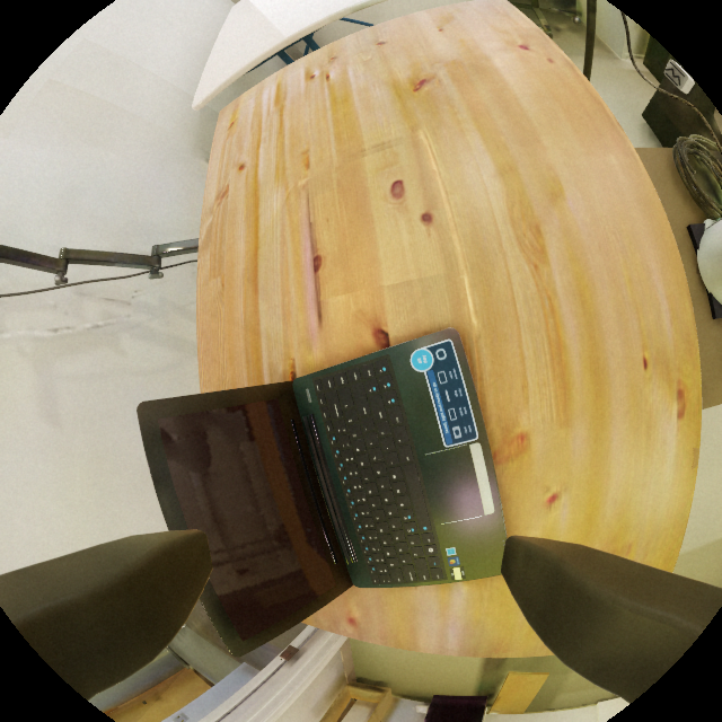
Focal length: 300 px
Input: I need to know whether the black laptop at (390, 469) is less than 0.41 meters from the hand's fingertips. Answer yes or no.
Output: Yes
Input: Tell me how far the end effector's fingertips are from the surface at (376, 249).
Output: Roughly 0.339 meters
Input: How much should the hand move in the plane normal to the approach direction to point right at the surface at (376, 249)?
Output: Right: 0.019 meters, up: 0.218 meters
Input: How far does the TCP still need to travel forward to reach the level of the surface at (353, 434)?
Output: Roughly 0.264 meters
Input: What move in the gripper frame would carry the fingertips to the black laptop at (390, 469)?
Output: Right: 0.033 meters, down: 0.038 meters, forward: 0.251 meters
